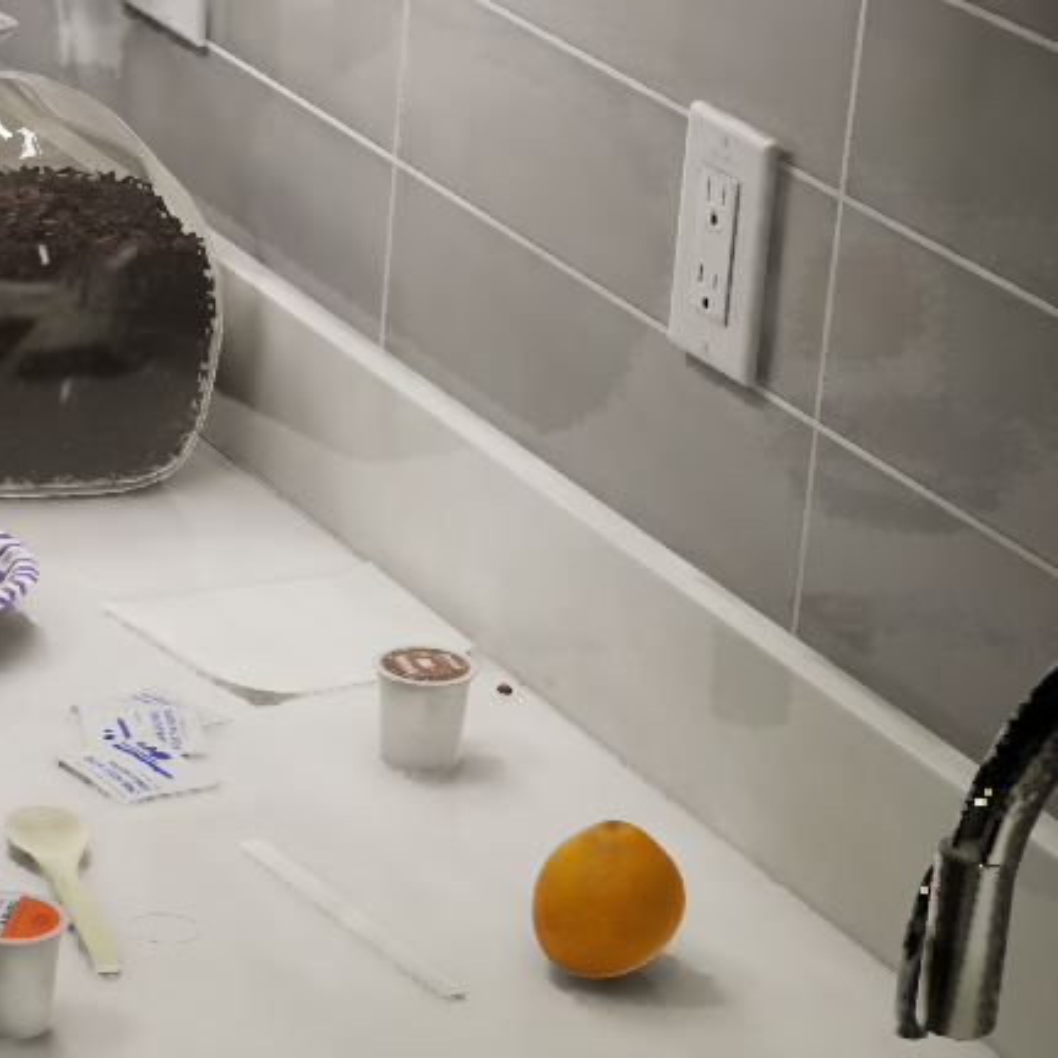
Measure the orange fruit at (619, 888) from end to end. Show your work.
Actual size ≈ 6.6 cm
Edge pixels: (548, 959), (661, 847)
Size in pixels = √((661 - 548)² + (959 - 847)²) = 159 px
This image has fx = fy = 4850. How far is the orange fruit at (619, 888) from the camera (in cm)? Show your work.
Distance from the camera = focal length · actual size / size in pixels = 4850 · 6.6 / 159 = 201.3 cm
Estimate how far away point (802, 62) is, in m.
2.09
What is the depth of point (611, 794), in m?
2.22
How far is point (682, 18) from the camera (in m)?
2.18
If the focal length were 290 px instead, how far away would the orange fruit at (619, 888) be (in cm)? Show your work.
Distance from the camera = focal length · actual size / size in pixels = 290 · 6.6 / 159 = 12.0 cm
